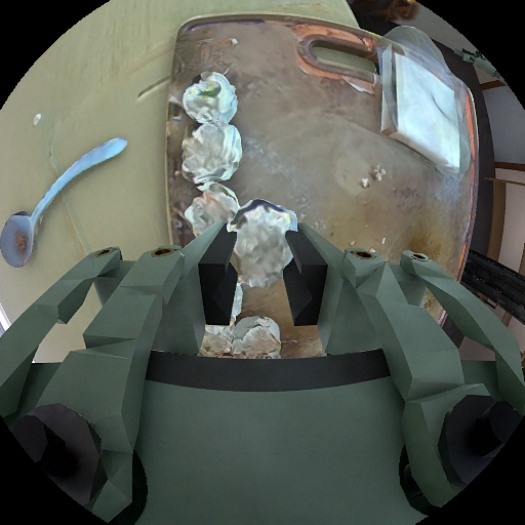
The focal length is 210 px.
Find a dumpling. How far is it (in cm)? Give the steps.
Position in the image: (267, 221)
Endpoints: (252, 286), (266, 200)
Size in the image = sqrt((266 - 252)^2 + (286 - 200)^2) = 87 px
Actual size ≈ 3.8 cm
Distance from the camera = focal length * actual size / size in the image = 210 * 3.8 / 87 = 9.2 cm
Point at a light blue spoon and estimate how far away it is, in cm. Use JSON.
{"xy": [96, 155], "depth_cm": 11.7}
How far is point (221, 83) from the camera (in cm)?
8.9
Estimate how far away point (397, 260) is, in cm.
15.6
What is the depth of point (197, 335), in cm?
5.2
